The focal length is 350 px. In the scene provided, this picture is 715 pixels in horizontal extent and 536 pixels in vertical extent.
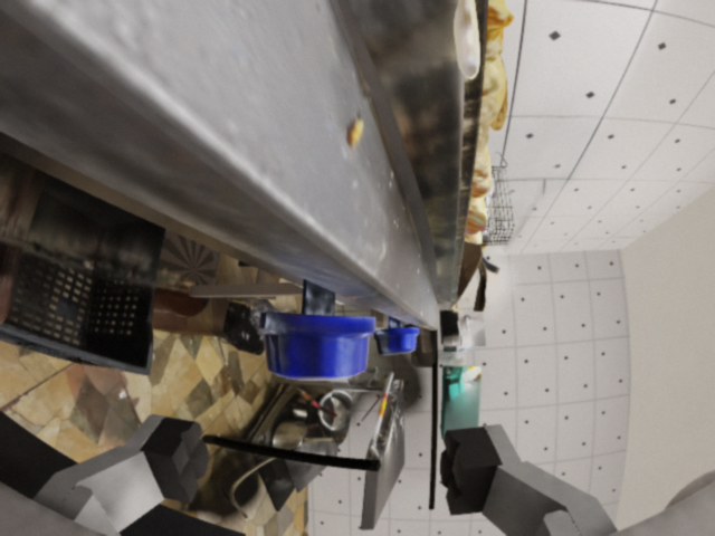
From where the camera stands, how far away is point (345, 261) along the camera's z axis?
8.1cm

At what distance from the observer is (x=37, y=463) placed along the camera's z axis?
0.21 m

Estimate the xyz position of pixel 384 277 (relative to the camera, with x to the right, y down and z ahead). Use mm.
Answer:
(10, 3, 128)

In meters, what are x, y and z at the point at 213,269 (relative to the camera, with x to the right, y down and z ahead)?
(-0.447, 0.005, 1.043)

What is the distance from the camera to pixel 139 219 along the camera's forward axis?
0.73m

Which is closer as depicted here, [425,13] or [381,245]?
[425,13]

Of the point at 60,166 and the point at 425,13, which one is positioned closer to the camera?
the point at 425,13

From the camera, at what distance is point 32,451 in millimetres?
234

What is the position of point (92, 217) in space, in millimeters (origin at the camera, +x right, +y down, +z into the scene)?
(-656, -126, 701)

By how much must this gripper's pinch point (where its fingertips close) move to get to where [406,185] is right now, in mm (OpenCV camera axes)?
(32, -85, 71)

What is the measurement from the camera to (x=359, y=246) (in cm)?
9.1

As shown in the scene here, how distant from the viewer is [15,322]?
1.600 ft

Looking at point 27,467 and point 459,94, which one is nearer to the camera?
point 459,94

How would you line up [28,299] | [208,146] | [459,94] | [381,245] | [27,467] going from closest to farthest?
1. [208,146]
2. [459,94]
3. [381,245]
4. [27,467]
5. [28,299]

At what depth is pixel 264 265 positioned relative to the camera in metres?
0.32

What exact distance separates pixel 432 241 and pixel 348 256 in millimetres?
172

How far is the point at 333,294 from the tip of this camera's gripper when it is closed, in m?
0.06

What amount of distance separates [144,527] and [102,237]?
80.7cm

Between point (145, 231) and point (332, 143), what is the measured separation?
82.8 centimetres

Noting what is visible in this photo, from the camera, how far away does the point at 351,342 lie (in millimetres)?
124

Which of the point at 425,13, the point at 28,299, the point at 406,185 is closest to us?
the point at 425,13

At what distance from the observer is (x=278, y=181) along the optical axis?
0.05 meters

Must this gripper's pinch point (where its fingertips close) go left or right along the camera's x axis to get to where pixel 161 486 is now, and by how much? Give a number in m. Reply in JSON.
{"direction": "left", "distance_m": 0.040}

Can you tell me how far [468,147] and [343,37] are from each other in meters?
0.10

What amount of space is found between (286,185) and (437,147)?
0.288ft

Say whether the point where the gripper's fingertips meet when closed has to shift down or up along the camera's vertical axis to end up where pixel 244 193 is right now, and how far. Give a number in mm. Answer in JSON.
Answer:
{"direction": "up", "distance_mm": 57}

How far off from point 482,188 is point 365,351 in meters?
0.23
